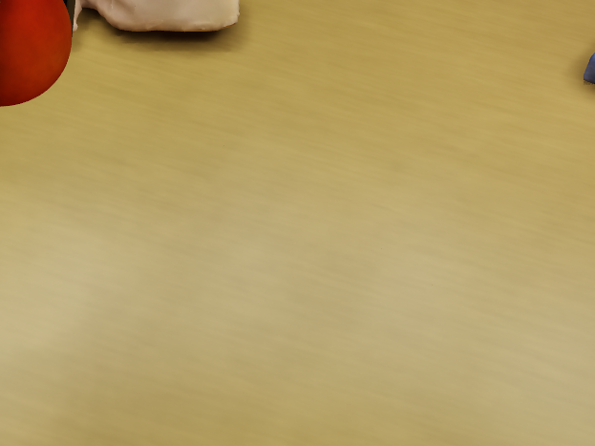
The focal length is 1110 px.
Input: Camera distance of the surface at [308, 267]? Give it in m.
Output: ~0.429 meters
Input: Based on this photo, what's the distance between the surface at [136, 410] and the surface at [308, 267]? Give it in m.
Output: ~0.093 meters
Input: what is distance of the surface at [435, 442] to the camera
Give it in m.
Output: ~0.382 meters
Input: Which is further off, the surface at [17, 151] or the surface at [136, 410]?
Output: the surface at [17, 151]
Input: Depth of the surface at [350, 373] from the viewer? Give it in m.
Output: ~0.397 meters
